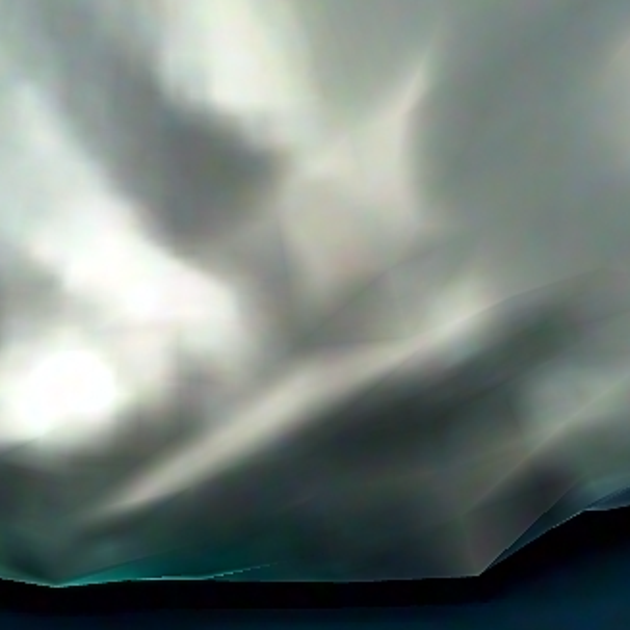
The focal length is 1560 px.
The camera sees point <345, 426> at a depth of 3.5 in.
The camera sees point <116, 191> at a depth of 3.1 in.
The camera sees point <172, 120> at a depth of 3.0 in.
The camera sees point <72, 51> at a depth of 2.9 in.
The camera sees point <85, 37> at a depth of 2.9 in.
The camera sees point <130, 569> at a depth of 3.7 in.
